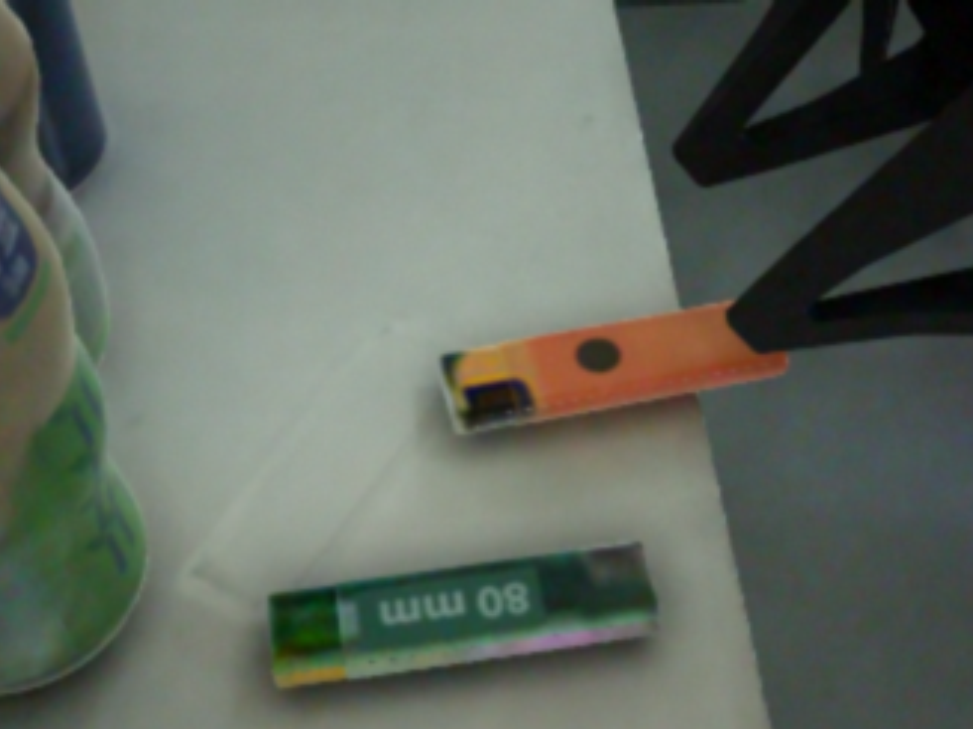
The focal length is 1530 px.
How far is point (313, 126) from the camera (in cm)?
42.2
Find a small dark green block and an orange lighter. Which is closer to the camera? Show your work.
Small dark green block: at (554, 611), depth ≈ 31.4 cm
Orange lighter: at (474, 373), depth ≈ 35.5 cm
Compare the depths: 31.4 < 35.5
Closer: small dark green block
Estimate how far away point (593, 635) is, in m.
0.314
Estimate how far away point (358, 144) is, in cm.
41.8
